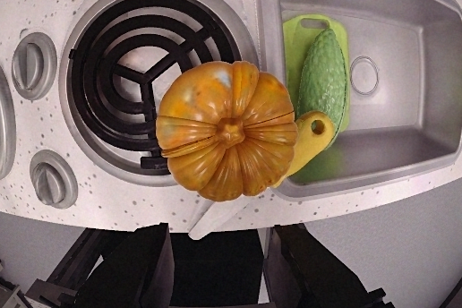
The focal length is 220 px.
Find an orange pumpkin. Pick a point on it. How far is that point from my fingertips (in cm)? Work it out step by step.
Where the fingertips would meet: at (221, 245), depth ≈ 8.3 cm
Orange pumpkin: at (192, 165), depth ≈ 7.9 cm
Ahead = object depth − fingertip depth = 7.9 − 8.3 = -0.4 cm
Right of the fingertips ≈ -1.1 cm
Down from the fingertips ≈ -3.4 cm
Distance = √(ahead² + right² + down²) = √((-0.4)² + (-1.1)² + (-3.4)²) = 3.6 cm
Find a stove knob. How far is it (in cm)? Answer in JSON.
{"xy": [22, 64], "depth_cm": 11.5}
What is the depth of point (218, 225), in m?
0.15
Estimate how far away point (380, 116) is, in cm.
20.3
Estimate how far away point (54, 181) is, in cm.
14.1
